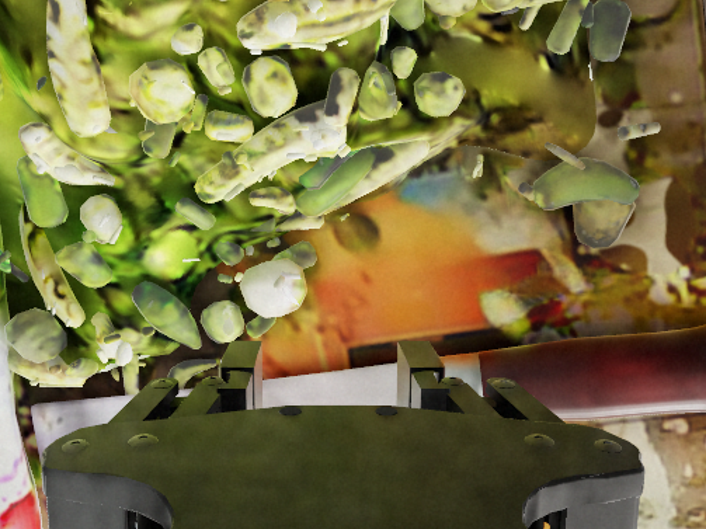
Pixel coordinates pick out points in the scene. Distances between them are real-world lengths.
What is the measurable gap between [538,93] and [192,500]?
0.820ft

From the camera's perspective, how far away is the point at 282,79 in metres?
0.27

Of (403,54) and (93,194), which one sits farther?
(93,194)

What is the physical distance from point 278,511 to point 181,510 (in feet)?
0.04

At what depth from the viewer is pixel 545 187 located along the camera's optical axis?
31.1 centimetres

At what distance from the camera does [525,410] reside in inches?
5.70

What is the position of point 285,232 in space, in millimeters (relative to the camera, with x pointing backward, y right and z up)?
(-327, -29, 14)

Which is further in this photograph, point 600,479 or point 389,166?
point 389,166

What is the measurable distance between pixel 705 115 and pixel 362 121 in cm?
13.5

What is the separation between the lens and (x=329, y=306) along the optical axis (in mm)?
332

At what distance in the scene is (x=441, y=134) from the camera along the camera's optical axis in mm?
301

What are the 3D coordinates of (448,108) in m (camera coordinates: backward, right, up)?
(-0.287, 0.035, 0.057)

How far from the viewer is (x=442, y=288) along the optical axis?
1.074ft

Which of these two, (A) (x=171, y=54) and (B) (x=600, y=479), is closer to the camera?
(B) (x=600, y=479)

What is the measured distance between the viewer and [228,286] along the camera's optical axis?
0.33 m

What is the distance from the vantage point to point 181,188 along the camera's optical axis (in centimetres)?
30.7

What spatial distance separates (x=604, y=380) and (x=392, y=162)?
4.61 inches
